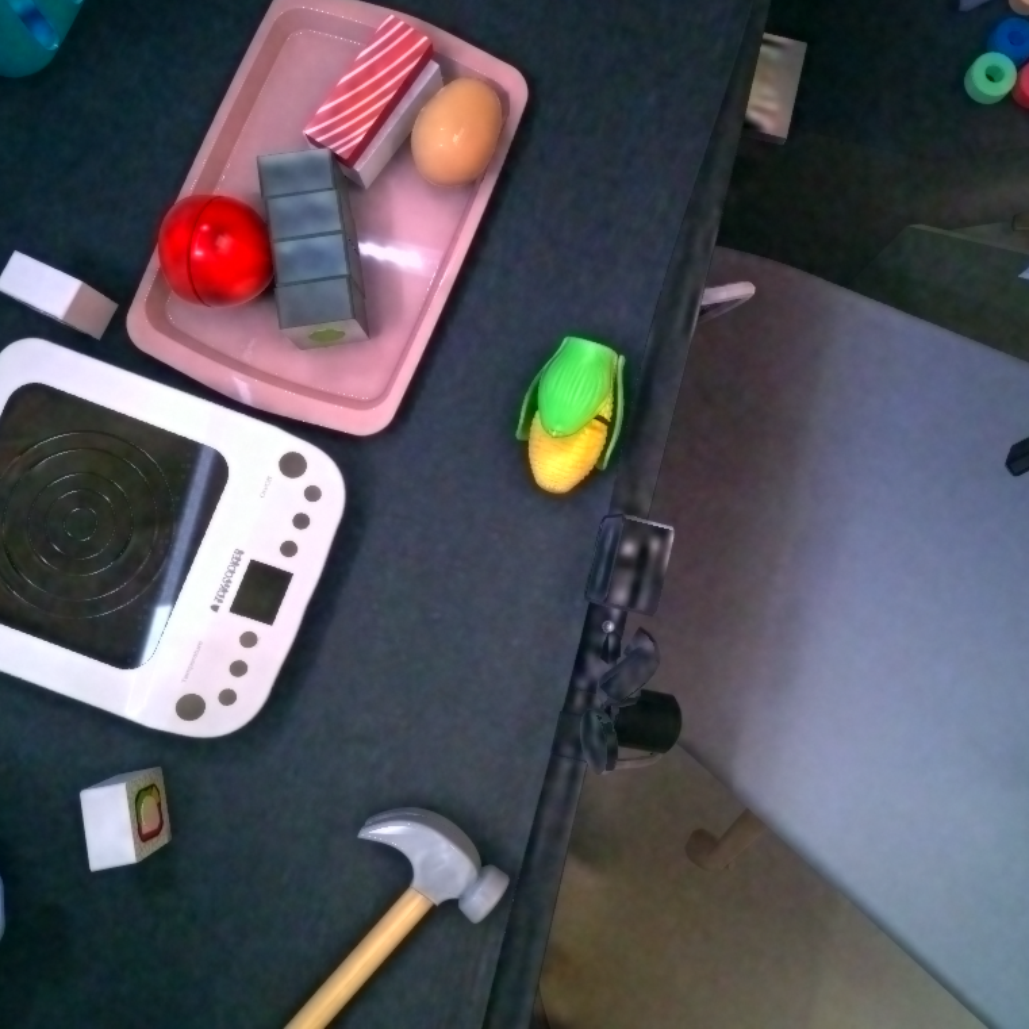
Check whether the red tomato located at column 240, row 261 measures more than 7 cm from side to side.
No.

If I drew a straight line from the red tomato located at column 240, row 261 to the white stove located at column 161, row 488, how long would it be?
Approx. 11.6 cm.

